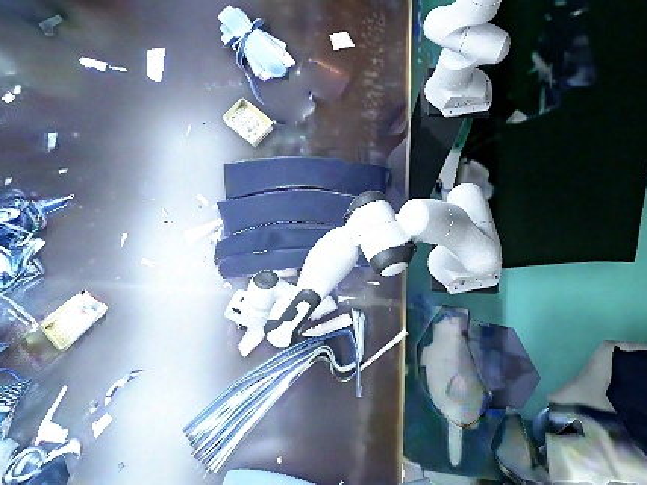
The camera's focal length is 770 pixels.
How much distance separates the camera from the point at (x=149, y=408) (feet)? A rough figure will do. Tell me briefly. The camera is 7 ft from the point at (x=149, y=408).
Tell me the distance from the viewpoint to the point at (x=381, y=338). I need it in feet. A rough figure will do. Tell me briefly. About 8 ft from the camera.
Find which of the point at (x=305, y=311) and the point at (x=70, y=137) lies farther from the camera. Tell me briefly. Looks like the point at (x=70, y=137).
I'd like the distance from the camera to the point at (x=470, y=97). I need it in feet. A rough figure will do. Tell me briefly. Around 8 ft.
Please determine how far apart the point at (x=305, y=311) and the point at (x=70, y=137) are. I need it in feet. A rough figure will do. Tell me briefly. Roughly 4 ft in a straight line.
